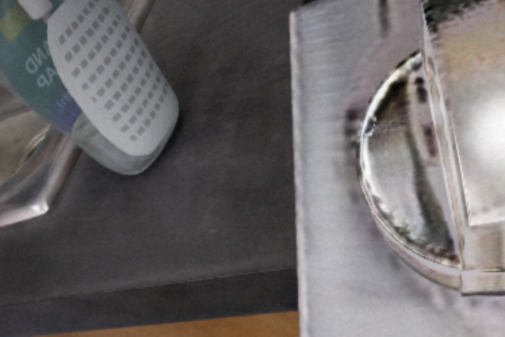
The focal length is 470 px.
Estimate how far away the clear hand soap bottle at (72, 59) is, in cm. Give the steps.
Physical span ≈ 7.2 cm
Edge pixels: (14, 96), (131, 23)
Apparent span = √((131 − 14)² + (96 − 23)²) = 138 px
Distance from the camera = focal length × physical span / apparent span = 470 × 7.2 / 138 = 24.5 cm
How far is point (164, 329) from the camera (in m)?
0.331
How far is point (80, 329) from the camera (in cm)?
27.2
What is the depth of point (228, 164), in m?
0.246
